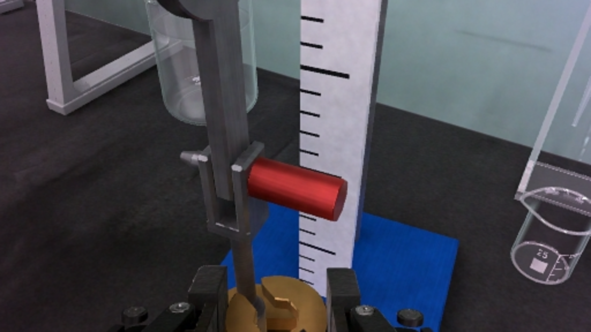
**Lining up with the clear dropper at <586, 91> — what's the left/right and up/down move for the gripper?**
0.186 meters to the right, then 0.056 meters up

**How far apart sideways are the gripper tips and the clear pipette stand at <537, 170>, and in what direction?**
0.186 meters to the right

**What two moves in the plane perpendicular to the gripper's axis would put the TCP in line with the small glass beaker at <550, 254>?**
0.150 meters to the right, then 0.035 meters down

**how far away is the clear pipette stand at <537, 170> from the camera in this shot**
0.360 meters

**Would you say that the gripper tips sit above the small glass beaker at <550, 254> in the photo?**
no

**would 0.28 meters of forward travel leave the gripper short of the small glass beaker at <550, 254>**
no

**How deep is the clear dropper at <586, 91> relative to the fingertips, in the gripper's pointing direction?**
0.174 meters

